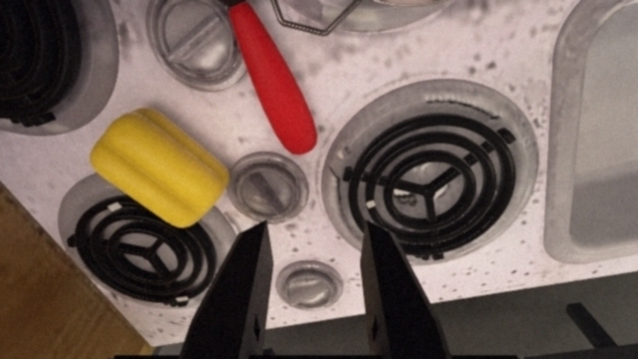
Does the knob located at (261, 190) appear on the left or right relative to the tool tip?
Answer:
left
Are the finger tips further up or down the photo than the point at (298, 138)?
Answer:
down
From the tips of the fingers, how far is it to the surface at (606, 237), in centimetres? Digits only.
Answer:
23.5
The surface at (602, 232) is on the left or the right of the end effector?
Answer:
right
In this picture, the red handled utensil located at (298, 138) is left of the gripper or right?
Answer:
left
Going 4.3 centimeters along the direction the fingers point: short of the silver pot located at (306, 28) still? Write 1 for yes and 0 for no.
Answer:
1
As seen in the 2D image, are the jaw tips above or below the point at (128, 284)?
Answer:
above
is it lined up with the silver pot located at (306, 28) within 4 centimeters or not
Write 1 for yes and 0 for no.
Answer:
0
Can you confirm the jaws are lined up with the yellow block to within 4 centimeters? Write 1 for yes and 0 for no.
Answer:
0
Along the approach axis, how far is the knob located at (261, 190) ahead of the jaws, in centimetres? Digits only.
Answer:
7.0
